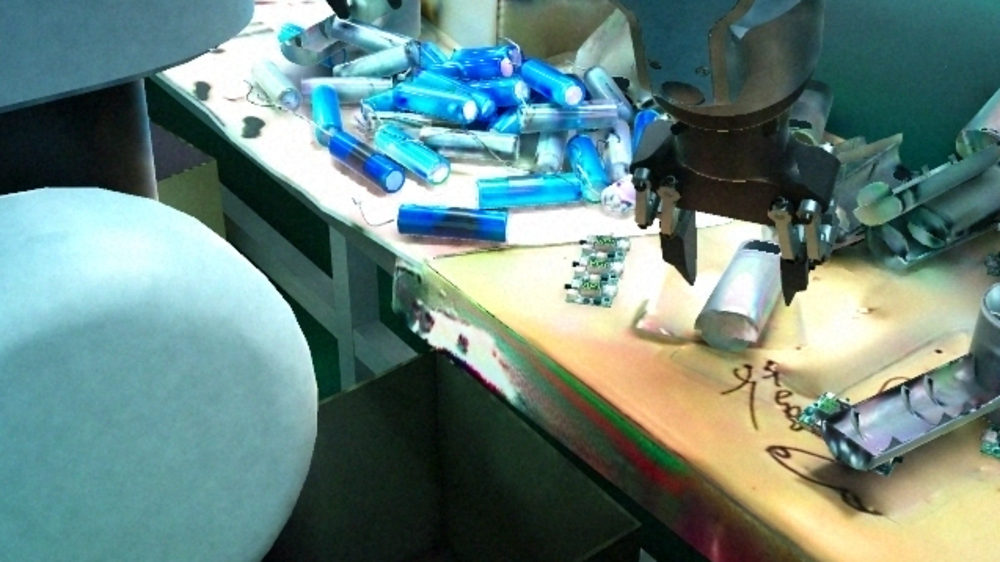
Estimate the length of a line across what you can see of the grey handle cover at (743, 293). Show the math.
Physical span ≈ 3.3 cm
Edge pixels: (719, 279), (772, 310)
Apparent span = √((772 - 719)² + (310 - 279)²) = 61 px
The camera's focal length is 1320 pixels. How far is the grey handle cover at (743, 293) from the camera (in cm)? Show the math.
Distance from the camera = focal length × physical span / apparent span = 1320 × 3.3 / 61 = 71.4 cm
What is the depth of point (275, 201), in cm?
227.1
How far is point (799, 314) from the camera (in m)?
0.718
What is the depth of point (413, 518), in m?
1.511
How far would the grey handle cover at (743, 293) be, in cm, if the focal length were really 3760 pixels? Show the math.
Distance from the camera = focal length × physical span / apparent span = 3760 × 3.3 / 61 = 203.4 cm
